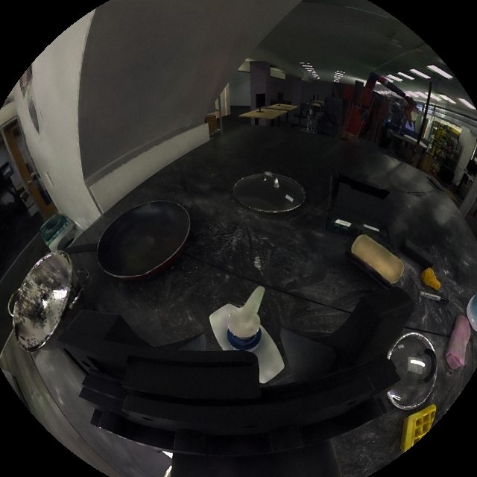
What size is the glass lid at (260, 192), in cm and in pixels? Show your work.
Actual span ~ 23.5 cm
Edges: (233, 192), (305, 192)
Apparent span = 305 - 233 = 72 px
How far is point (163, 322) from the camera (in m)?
0.314
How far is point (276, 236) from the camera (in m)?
0.458
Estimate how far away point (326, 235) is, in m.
0.453
